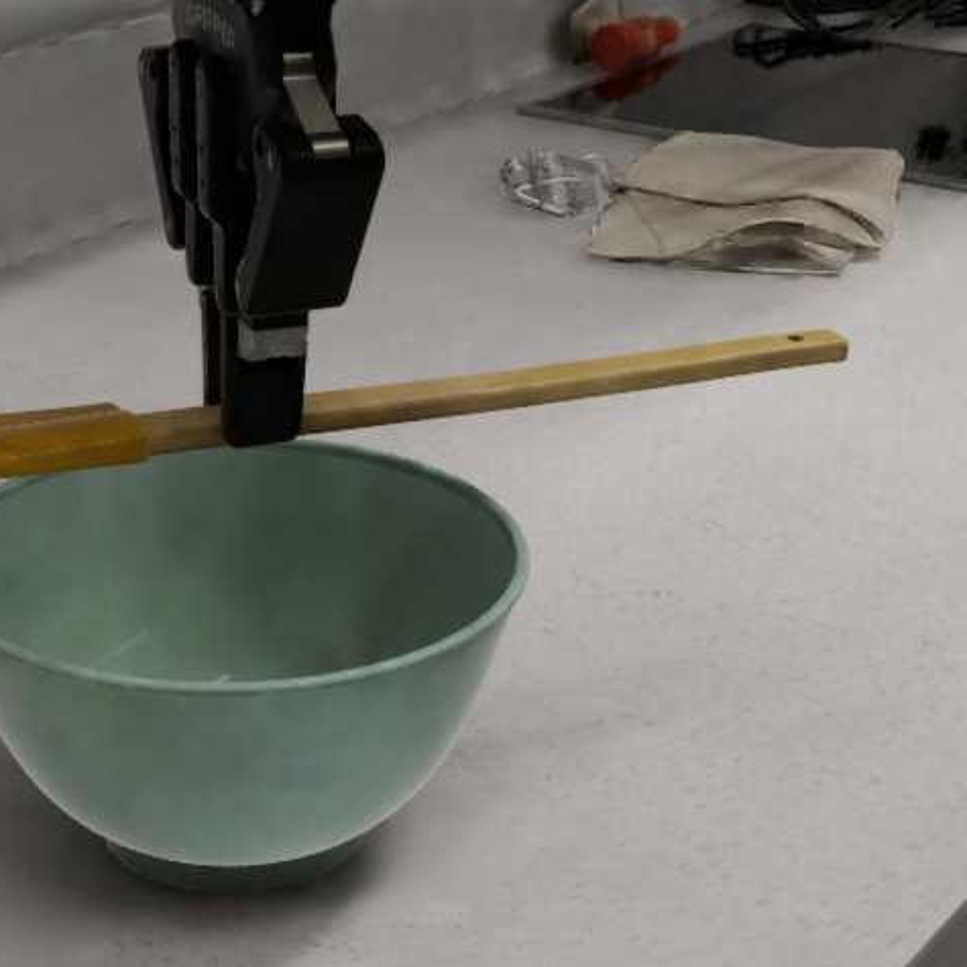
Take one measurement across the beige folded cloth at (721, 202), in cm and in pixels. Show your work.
True size ≈ 14.7 cm
Edge pixels: (613, 193), (893, 218)
Size in pixels = √((893 − 613)² + (218 − 193)²) = 281 px
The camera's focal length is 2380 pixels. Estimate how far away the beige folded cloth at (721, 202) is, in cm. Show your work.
Depth = focal length × true size / size in pixels = 2380 × 14.7 / 281 = 124.5 cm
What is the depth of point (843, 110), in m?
1.440
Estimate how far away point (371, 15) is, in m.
1.396
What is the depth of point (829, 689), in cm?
77.3
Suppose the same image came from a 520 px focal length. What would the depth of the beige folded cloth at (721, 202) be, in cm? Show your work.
Depth = focal length × true size / size in pixels = 520 × 14.7 / 281 = 27.2 cm
